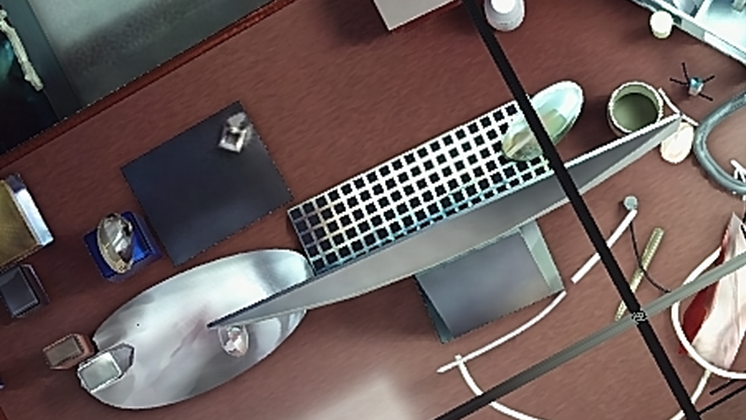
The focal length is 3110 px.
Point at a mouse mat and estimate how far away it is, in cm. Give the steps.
Position in the image: (229, 157)
Opposite edges: (147, 218), (266, 150)
Span in pixels = √((266 − 147)² + (218 − 150)²) = 137 px
Real span ≈ 19.2 cm
Distance = focal length × real span ÷ span in pixels = 3110 × 19.2 ÷ 137 = 435.9 cm
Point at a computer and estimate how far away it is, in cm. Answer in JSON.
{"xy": [516, 265], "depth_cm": 417.9}
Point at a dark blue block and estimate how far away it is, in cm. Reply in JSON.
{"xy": [131, 243], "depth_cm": 422.3}
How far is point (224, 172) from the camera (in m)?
4.37
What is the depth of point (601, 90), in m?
4.36
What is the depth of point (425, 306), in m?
4.34
